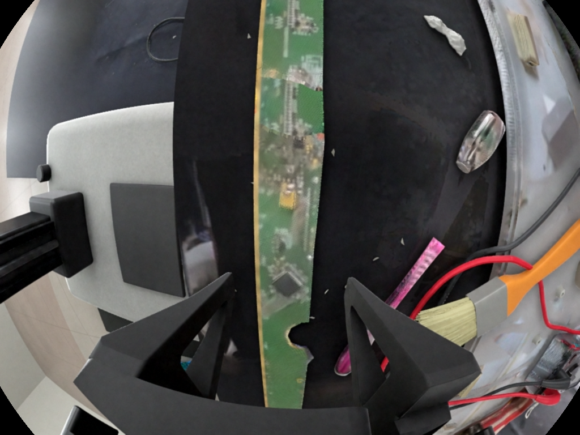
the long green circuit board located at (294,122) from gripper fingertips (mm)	82
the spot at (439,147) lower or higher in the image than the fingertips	higher
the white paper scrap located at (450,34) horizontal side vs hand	right
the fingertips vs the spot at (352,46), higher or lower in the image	lower
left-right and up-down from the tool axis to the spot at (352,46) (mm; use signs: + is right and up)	31, 121
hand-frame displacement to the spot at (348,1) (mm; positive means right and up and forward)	31, 153, 42
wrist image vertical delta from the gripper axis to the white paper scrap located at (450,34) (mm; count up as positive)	144
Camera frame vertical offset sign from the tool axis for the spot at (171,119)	up
